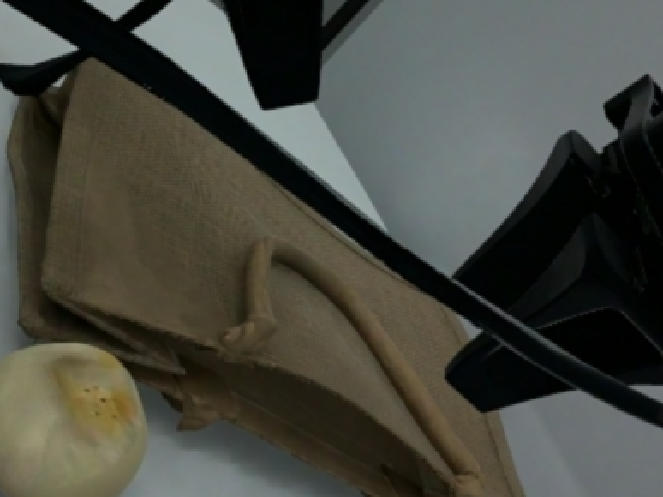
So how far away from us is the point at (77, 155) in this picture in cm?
52
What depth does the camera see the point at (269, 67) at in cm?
34
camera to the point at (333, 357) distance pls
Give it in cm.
54
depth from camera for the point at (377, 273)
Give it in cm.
76
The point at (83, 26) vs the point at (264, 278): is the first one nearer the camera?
Yes
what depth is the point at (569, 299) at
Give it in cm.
28
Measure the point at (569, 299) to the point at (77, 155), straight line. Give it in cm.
32
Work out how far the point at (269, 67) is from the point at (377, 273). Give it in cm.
43
